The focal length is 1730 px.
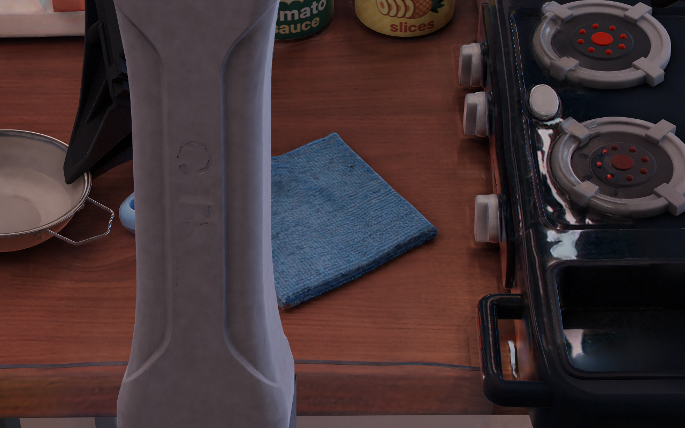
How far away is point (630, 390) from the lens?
82.3 centimetres

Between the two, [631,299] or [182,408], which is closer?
[182,408]

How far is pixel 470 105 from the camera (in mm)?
1002

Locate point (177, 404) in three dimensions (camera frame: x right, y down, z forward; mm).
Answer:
(-62, 72, 650)

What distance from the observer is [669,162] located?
0.95 metres

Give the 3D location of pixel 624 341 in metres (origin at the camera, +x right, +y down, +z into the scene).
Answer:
(0.145, 0.066, 0.890)

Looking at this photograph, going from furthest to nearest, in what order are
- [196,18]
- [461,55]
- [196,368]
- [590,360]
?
[461,55] → [590,360] → [196,368] → [196,18]

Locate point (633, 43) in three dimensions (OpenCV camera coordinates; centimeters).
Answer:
(17.3, -10.2, 102.7)

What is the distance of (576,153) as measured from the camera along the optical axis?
953 millimetres

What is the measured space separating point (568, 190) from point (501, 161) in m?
0.05

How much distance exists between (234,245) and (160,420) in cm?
7.7

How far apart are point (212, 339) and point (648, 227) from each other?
0.35 m

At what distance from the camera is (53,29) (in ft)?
3.60

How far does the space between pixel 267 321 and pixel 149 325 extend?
0.145 feet

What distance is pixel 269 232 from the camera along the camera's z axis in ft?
2.19

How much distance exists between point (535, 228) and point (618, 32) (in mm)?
182

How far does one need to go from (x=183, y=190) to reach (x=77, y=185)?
0.37 metres

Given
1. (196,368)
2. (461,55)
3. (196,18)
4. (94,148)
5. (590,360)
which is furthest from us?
(461,55)

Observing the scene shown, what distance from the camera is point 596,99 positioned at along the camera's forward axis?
3.261 ft

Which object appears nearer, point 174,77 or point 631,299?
point 174,77

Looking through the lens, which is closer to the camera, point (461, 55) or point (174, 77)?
point (174, 77)

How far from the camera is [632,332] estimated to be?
0.89 meters

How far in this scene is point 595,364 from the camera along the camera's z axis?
2.880 ft
